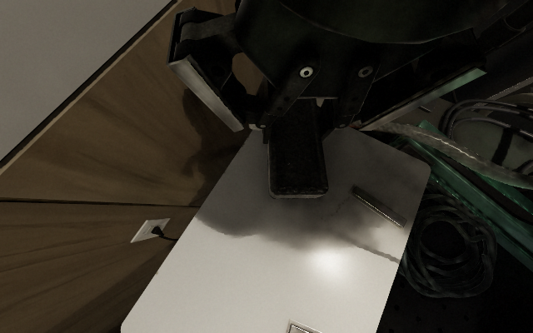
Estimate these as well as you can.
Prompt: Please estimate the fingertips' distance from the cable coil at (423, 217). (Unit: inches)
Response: 7.7

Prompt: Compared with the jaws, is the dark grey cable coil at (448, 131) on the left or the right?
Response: right

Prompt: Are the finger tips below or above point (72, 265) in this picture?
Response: above

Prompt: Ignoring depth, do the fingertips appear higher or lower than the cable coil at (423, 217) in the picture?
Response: higher

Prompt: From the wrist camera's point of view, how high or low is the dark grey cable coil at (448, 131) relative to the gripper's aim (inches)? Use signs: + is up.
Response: 1.6

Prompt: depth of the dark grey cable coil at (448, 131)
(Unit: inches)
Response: 9.7

